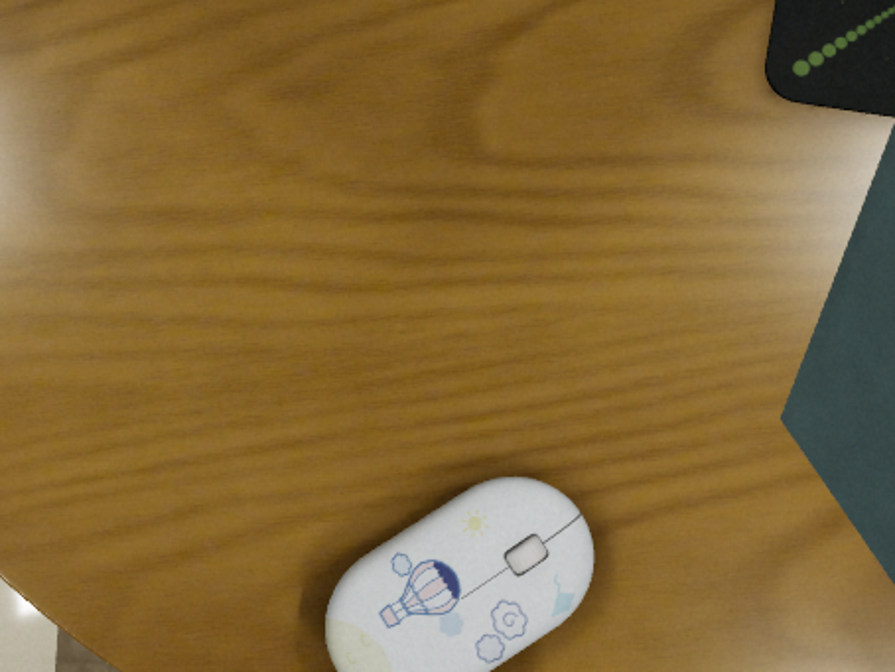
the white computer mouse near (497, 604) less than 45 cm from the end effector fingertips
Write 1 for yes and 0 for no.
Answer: 1
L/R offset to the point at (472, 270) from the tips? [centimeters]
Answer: right: 5.6 cm
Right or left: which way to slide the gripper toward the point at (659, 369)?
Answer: right
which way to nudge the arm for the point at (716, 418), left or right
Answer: right
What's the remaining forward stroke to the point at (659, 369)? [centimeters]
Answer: 21.4 cm
